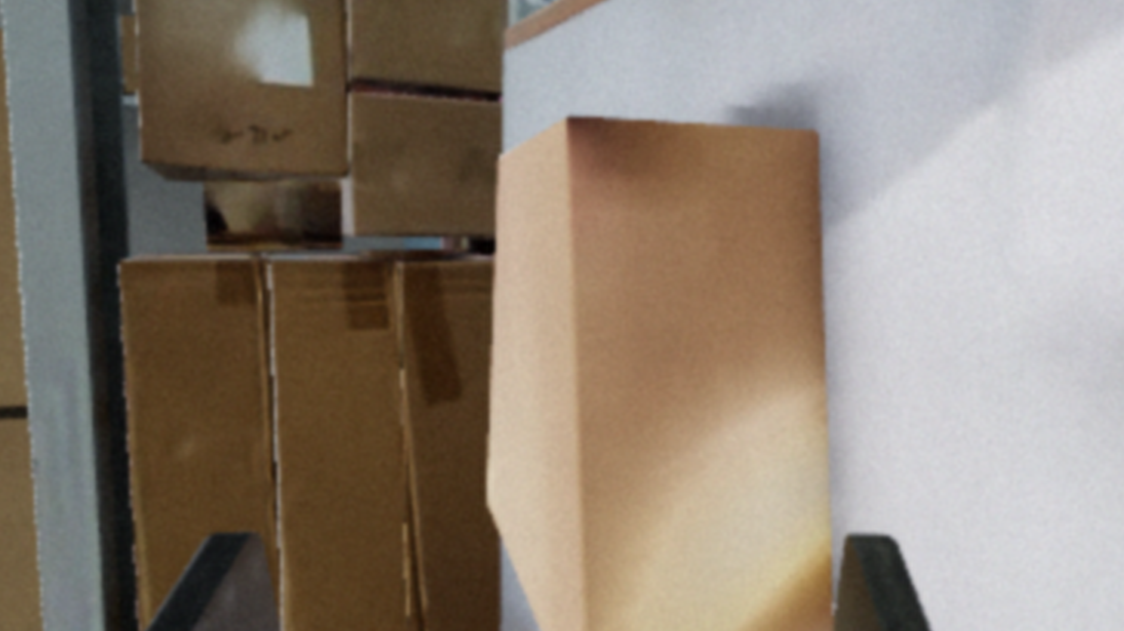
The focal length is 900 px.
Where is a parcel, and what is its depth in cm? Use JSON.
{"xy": [629, 583], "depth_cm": 25.6}
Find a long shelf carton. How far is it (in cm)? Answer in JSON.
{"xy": [315, 392], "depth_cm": 98.2}
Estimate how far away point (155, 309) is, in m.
0.926
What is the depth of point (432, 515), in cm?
105.2
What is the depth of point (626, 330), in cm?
25.5
